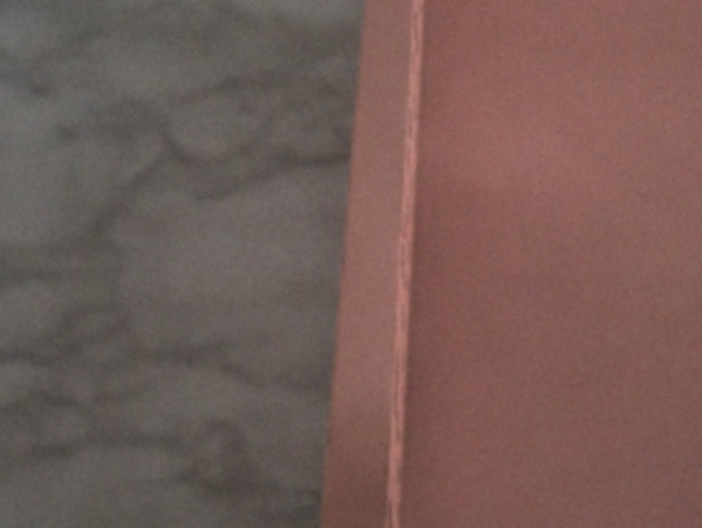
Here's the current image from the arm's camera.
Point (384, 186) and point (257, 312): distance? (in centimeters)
9.1

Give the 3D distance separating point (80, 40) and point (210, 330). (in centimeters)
7.3

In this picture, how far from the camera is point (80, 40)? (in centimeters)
21.0

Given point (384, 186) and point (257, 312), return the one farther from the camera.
point (257, 312)

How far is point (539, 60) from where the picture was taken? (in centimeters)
20.7

